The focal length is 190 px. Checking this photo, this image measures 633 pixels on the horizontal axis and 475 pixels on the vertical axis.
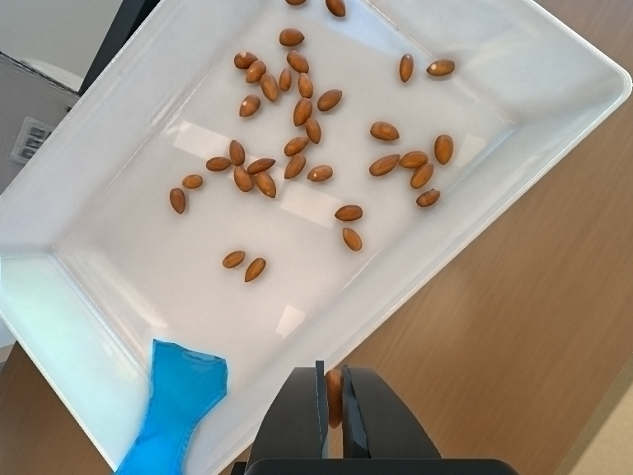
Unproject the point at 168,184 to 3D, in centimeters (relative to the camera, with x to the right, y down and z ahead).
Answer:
(-12.9, -4.6, 16.6)

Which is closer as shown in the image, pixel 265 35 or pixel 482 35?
pixel 482 35

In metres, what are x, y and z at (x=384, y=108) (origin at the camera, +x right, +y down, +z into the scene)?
(0.052, -0.099, 0.146)

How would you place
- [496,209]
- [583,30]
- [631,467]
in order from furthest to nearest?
[631,467] > [583,30] > [496,209]

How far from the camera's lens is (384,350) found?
146 millimetres

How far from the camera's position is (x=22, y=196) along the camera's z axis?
14.3 centimetres

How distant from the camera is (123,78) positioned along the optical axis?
0.446 ft

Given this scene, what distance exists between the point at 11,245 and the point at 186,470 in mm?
227

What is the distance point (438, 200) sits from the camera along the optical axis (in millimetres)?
139

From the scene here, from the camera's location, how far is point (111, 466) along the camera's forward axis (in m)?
0.12

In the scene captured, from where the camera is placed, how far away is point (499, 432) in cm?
13.7

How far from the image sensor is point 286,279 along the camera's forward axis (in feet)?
0.50

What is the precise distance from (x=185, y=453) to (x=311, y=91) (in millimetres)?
294

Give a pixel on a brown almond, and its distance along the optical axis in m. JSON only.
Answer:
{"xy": [405, 71], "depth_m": 0.138}

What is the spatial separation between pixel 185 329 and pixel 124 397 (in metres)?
0.06

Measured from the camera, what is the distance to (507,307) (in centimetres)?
13.7

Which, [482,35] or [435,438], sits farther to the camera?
[435,438]

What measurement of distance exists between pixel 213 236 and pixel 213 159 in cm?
6.2
